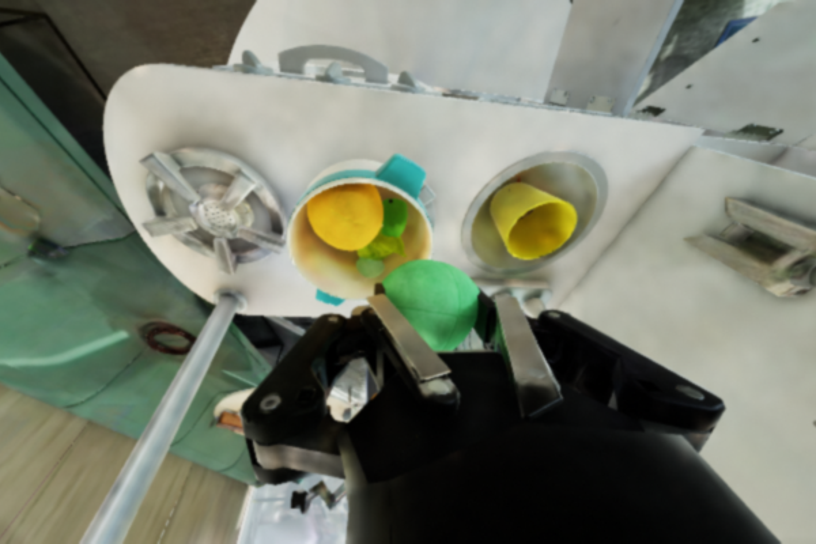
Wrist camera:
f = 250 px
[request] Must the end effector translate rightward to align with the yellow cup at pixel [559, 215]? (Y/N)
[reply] Y
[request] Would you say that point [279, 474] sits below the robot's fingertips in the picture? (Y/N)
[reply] Y
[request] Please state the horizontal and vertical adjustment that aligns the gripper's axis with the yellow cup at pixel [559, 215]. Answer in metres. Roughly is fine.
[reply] right by 0.19 m, up by 0.04 m
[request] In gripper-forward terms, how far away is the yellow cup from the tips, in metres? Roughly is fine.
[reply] 0.14 m
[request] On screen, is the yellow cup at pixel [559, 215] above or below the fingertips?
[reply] above
